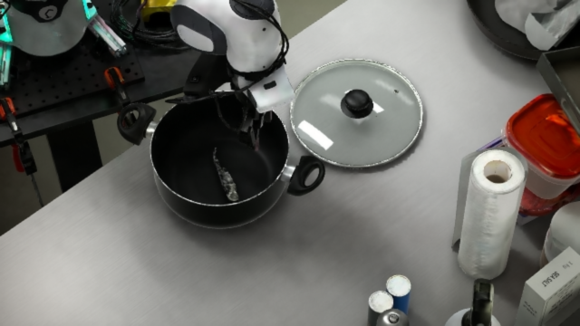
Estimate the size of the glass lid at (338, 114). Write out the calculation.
Physical size ~ 24.6 cm
Edge pixels: (289, 114), (423, 114)
Size in the image = 423 - 289 = 134 px
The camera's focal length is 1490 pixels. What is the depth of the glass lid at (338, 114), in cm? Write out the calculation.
Depth = focal length * physical size / size in the image = 1490 * 24.6 / 134 = 273.5 cm
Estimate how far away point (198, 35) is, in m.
2.311
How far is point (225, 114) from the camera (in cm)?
270.3
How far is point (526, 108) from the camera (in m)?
2.500
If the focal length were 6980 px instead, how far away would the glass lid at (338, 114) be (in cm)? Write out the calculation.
Depth = focal length * physical size / size in the image = 6980 * 24.6 / 134 = 1281.4 cm
